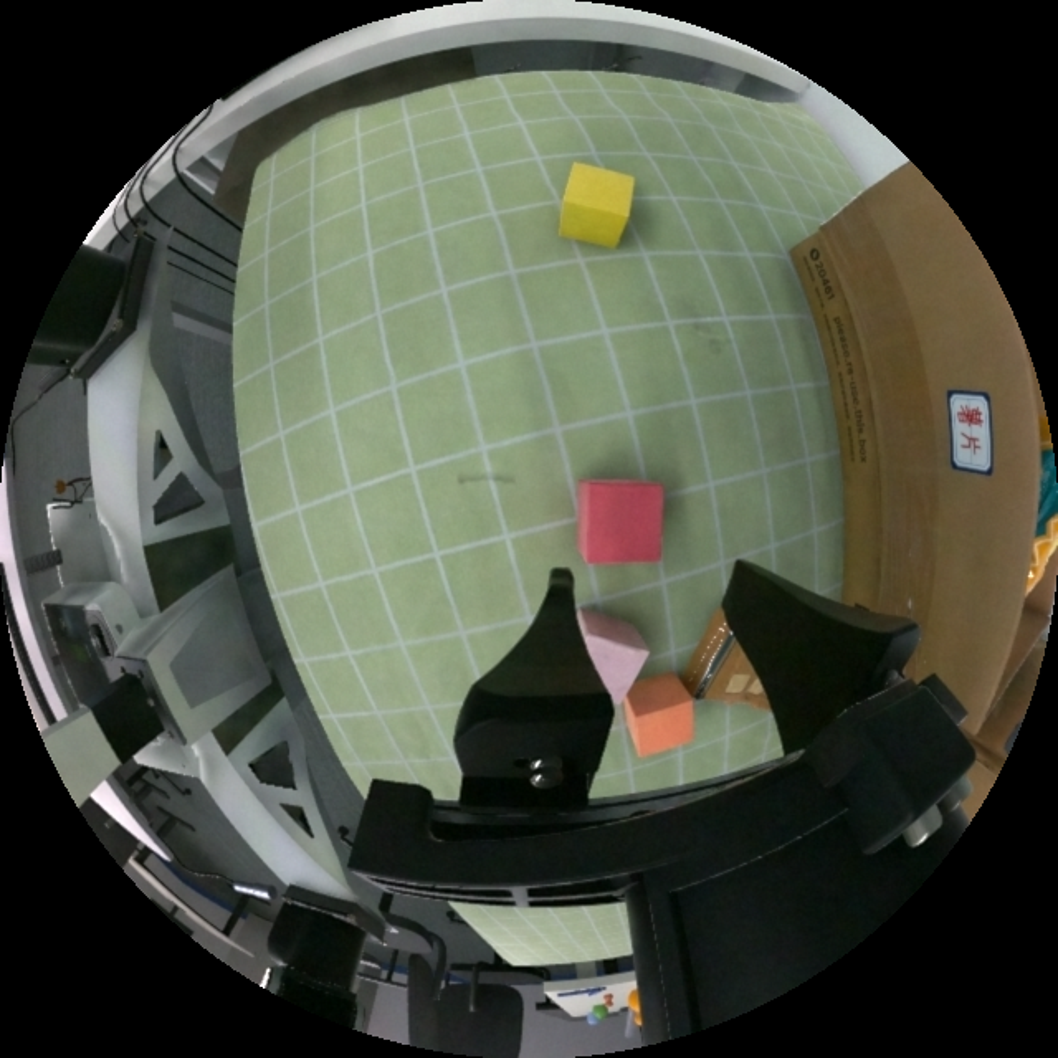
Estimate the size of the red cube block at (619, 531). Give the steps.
Actual size ≈ 3.7 cm
Endpoints: (619, 479), (619, 563)
Size in pixels = 563 - 479 = 84 px
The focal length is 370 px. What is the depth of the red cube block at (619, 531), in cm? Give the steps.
Distance = focal length · actual size / size in pixels = 370 · 3.7 / 84 = 16.3 cm
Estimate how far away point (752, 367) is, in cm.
17.7
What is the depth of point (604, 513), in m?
0.156
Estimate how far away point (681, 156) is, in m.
0.149
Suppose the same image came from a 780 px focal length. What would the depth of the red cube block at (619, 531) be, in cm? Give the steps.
Distance = focal length · actual size / size in pixels = 780 · 3.7 / 84 = 34.4 cm
